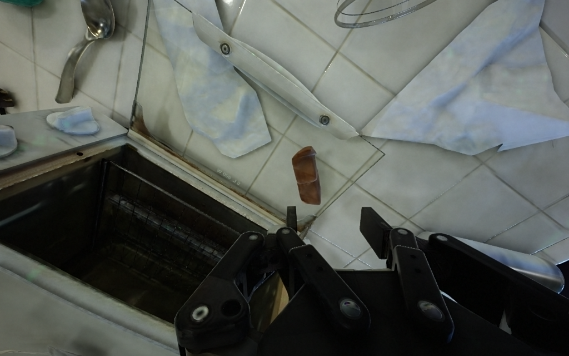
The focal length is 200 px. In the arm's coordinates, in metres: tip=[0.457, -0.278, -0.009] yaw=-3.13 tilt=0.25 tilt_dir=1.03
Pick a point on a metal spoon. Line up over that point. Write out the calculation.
Metal spoon: pixel (100, 12)
Going straight down, the gripper lands at: (324, 172)
Error right in the picture ≈ -0.264 m
Error up in the picture ≈ 0.170 m
Picture right, in the arm's axes = (cos(yaw), sin(yaw)) = (cos(-3.13), sin(-3.13)) = (-1.000, -0.012)
Picture up, in the arm's axes = (-sin(yaw), cos(yaw)) = (0.012, -1.000)
Move = error right × picture right + error up × picture up = -0.264 × (-1.000, -0.012) + 0.170 × (0.012, -1.000) = (0.266, -0.167) m
New position = tip + move = (0.457, -0.278) + (0.266, -0.167) = (0.723, -0.445) m
Length of the move = √(0.266² + (-0.167)²) = 0.314 m
Lined up before the move (within 0.02 m)? 0.314 ≥ 0.02, so no
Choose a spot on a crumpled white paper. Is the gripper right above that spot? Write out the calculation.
Crumpled white paper: pixel (509, 79)
Going straight down, the gripper lands at: (324, 172)
Error right in the picture ≈ 0.169 m
Error up in the picture ≈ 0.098 m
Picture right, in the arm's axes = (cos(yaw), sin(yaw)) = (cos(-3.13), sin(-3.13)) = (-1.000, -0.012)
Picture up, in the arm's axes = (-sin(yaw), cos(yaw)) = (0.012, -1.000)
Move = error right × picture right + error up × picture up = 0.169 × (-1.000, -0.012) + 0.098 × (0.012, -1.000) = (-0.168, -0.100) m
New position = tip + move = (0.457, -0.278) + (-0.168, -0.100) = (0.289, -0.378) m
Length of the move = √((-0.168)² + (-0.100)²) = 0.196 m
Lined up (within 0.02 m)? 0.196 ≥ 0.02, so no
